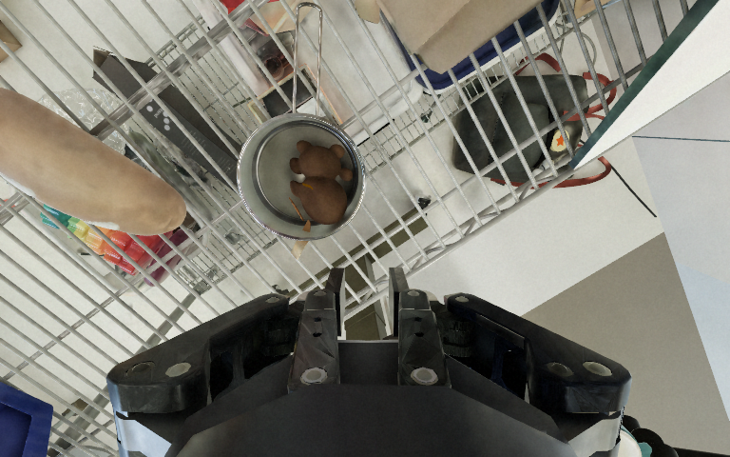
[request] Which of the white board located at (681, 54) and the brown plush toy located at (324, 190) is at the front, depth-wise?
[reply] Going with the white board.
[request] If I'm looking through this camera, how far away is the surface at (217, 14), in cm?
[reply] I'd estimate 56.9 cm.
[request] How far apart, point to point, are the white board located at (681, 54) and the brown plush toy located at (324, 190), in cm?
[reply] approx 21.2 cm
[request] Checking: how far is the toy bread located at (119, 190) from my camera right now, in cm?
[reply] Somewhere near 20.1 cm.
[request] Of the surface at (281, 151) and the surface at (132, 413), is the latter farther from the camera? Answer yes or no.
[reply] No
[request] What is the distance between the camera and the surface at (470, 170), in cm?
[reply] Approximately 93.0 cm.
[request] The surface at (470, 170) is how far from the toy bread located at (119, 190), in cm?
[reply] Roughly 88.8 cm.
